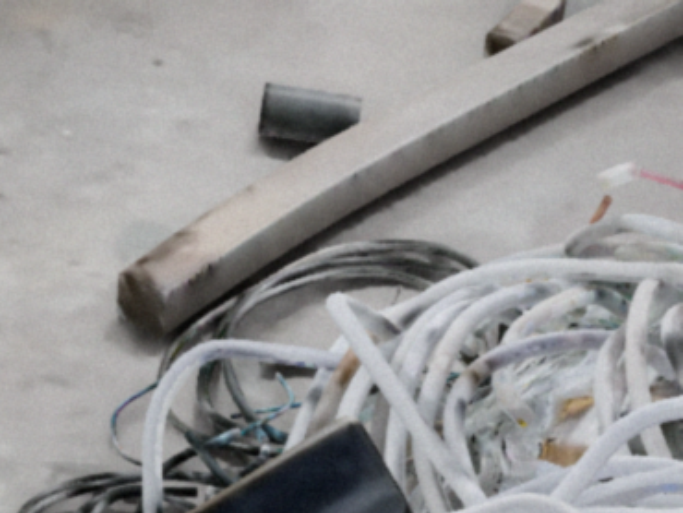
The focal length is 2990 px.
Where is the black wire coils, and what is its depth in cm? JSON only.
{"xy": [266, 292], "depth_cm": 169.1}
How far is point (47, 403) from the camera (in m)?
1.635
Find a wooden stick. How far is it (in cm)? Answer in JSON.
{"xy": [456, 120], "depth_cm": 181.1}
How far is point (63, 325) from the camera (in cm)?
168.7
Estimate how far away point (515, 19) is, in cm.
191.7
